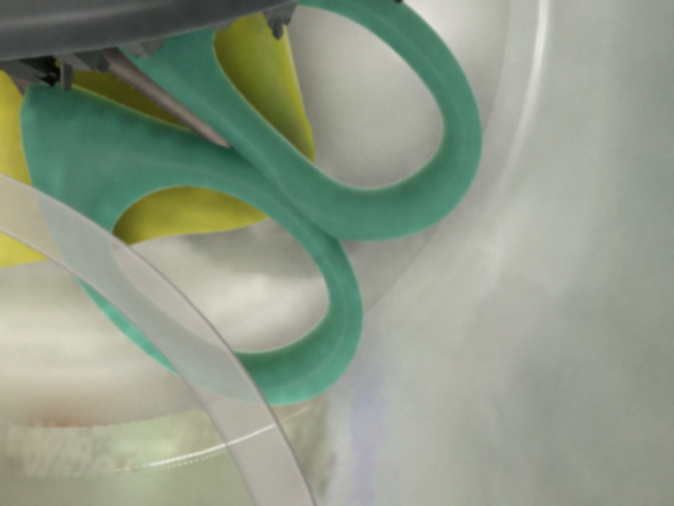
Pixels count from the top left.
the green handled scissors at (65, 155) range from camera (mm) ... 138
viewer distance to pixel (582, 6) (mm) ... 145
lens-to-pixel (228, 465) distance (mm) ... 175
